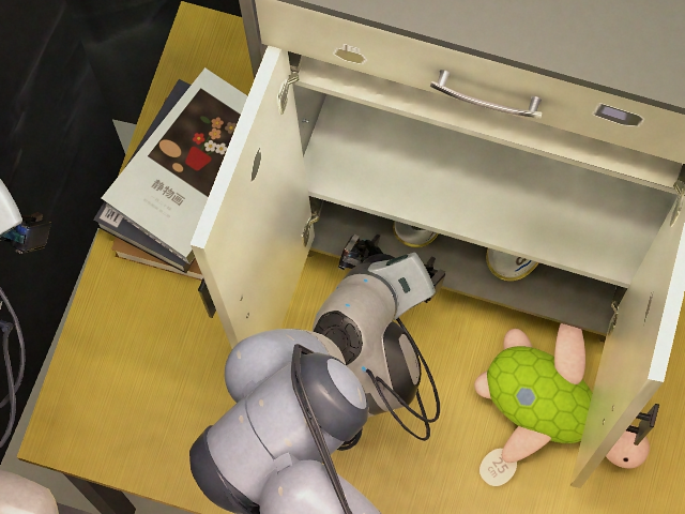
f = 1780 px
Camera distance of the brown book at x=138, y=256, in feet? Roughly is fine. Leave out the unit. 9
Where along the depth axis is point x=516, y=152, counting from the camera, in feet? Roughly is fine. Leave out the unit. 8
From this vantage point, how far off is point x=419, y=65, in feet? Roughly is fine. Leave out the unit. 6
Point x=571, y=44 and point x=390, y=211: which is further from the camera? point x=390, y=211
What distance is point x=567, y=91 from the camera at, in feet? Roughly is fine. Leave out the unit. 6
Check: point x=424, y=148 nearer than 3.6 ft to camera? No.
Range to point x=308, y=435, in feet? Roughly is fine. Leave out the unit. 6
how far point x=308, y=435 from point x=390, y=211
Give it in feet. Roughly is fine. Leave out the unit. 2
